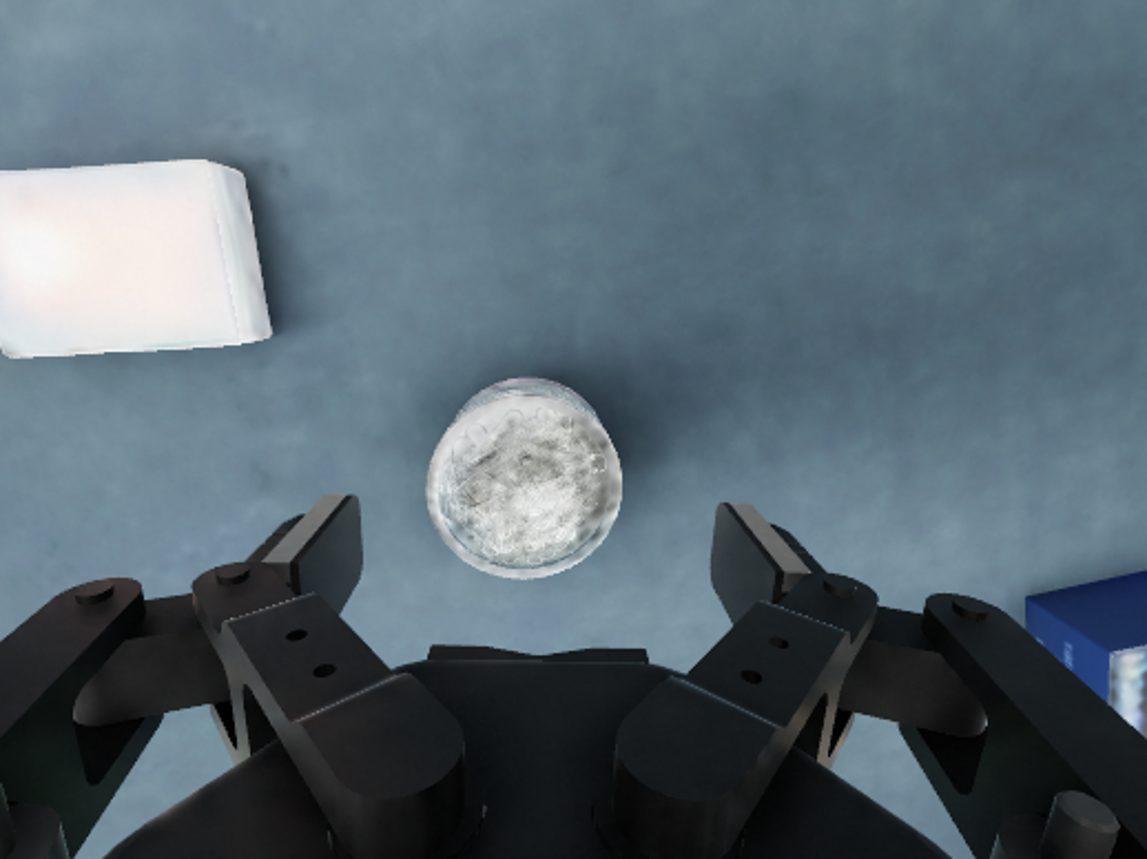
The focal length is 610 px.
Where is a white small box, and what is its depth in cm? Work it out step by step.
Position in the image: (89, 277)
Edges: (107, 166), (118, 351)
Span in the image = sqrt((118 - 107)^2 + (351 - 166)^2) = 185 px
Physical span: about 5.2 cm
Distance from the camera = focal length * physical span / span in the image = 610 * 5.2 / 185 = 17.1 cm
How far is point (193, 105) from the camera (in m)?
0.188
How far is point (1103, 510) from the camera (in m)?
0.232
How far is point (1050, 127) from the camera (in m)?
0.195
